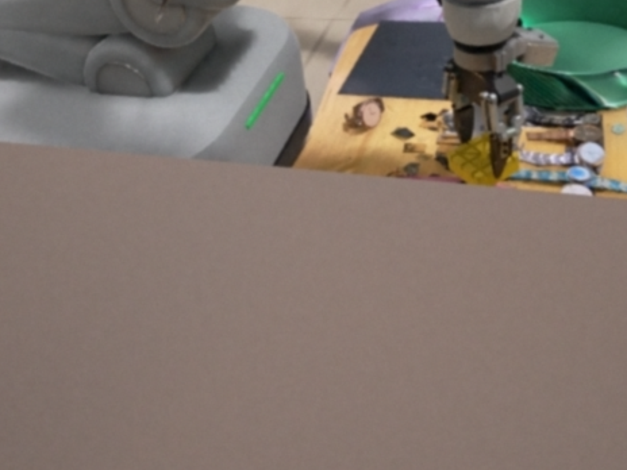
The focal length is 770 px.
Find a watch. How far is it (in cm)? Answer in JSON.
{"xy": [580, 137], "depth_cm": 95.4}
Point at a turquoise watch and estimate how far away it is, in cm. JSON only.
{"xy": [608, 184], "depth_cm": 88.6}
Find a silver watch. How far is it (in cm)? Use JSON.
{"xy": [584, 154], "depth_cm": 91.7}
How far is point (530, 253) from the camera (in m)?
0.465
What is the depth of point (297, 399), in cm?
40.2
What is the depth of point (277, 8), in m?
2.034
